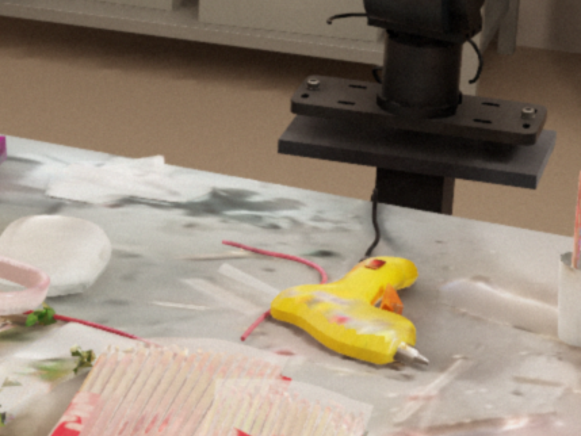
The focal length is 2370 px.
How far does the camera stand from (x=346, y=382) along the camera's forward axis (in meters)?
1.547

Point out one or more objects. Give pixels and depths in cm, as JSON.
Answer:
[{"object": "yellow hot glue gun", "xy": [355, 328], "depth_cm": 157.7}]

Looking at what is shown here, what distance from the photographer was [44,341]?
157.3 cm

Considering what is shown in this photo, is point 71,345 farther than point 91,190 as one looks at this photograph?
No

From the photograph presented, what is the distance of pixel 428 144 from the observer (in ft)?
6.269

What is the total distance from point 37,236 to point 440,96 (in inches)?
14.62

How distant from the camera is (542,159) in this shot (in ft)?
6.210

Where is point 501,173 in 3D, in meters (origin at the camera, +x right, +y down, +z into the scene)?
(0.166, -0.035, 1.867)

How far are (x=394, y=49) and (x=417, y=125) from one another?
0.063 metres

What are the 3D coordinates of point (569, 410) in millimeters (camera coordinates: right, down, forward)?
(180, 124, 1526)

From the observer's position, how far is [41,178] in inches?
72.57

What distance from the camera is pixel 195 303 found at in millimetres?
1646

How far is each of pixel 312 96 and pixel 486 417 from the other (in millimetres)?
469

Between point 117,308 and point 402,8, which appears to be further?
point 402,8

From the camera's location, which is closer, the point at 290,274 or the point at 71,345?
the point at 71,345

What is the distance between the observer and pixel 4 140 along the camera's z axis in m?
1.865

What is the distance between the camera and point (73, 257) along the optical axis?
1.651 meters

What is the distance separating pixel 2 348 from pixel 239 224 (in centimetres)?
27.3
